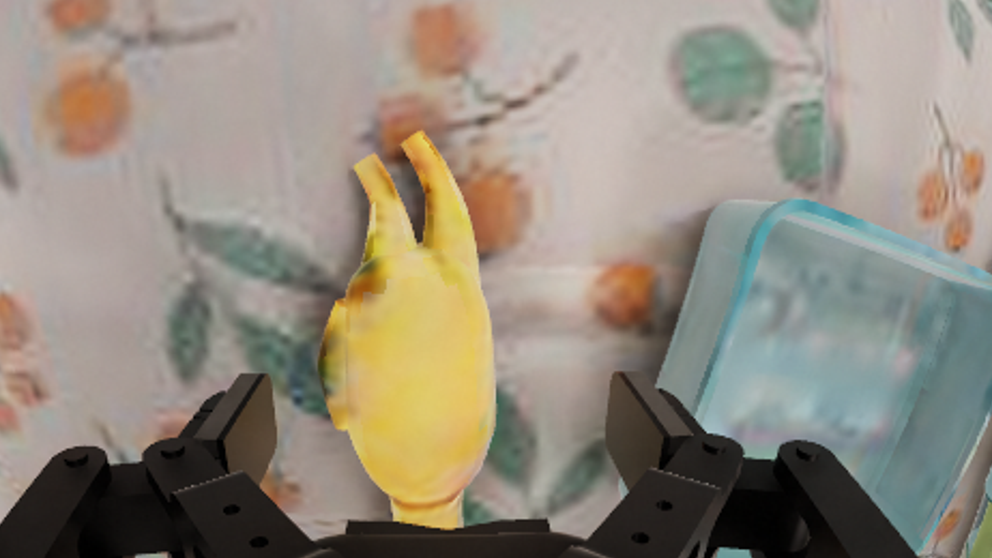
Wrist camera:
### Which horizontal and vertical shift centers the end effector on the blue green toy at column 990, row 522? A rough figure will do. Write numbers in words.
twenty-eight centimetres right, then nine centimetres down

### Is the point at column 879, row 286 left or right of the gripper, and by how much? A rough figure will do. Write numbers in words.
sixteen centimetres right

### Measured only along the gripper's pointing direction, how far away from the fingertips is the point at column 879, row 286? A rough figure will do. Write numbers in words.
three centimetres

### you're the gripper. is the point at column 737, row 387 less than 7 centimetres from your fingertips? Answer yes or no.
no

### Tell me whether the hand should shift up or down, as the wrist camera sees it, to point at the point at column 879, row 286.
up

